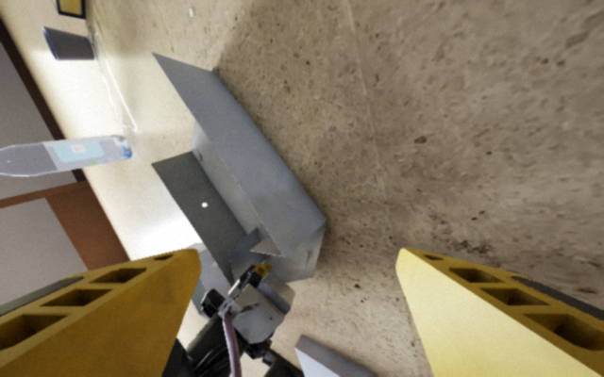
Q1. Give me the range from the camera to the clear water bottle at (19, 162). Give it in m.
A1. 0.530

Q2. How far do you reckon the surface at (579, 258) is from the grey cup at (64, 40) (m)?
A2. 1.002

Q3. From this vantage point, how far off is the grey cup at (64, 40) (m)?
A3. 0.526

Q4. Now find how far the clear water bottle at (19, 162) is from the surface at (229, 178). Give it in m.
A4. 0.642

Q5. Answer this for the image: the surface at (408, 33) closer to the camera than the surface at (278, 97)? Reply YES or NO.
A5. YES

